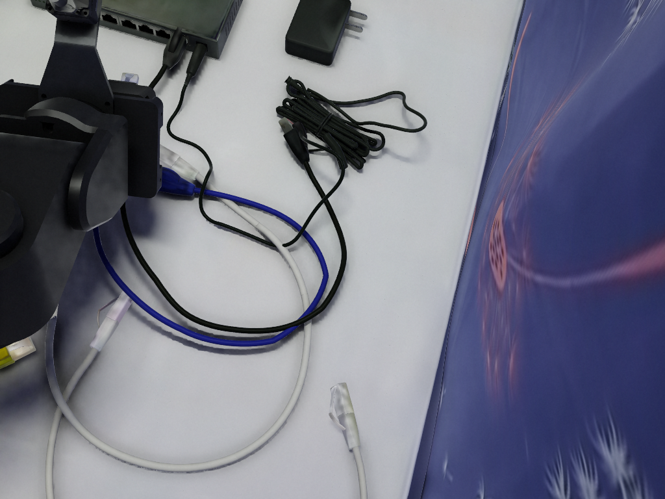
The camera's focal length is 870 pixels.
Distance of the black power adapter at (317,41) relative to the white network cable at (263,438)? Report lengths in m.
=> Roughly 0.305 metres
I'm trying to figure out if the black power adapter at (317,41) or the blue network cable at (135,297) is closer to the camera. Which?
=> The blue network cable
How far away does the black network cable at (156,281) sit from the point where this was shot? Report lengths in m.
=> Roughly 0.586 metres
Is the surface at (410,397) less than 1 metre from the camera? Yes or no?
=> Yes
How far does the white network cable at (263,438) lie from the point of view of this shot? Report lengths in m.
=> Roughly 0.577 metres
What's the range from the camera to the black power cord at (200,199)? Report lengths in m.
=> Roughly 0.631 metres
